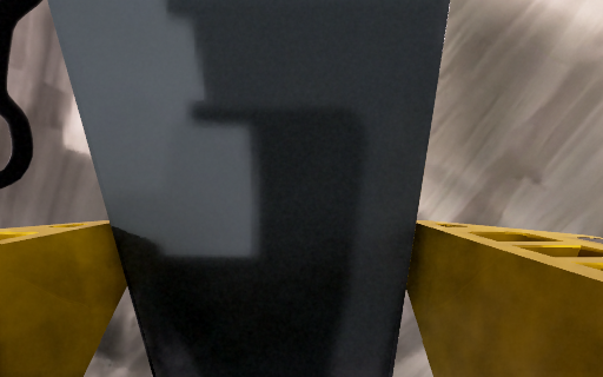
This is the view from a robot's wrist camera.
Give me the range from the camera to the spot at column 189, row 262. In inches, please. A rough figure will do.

3

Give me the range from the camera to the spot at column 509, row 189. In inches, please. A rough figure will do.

13

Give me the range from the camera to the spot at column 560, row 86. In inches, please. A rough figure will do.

11

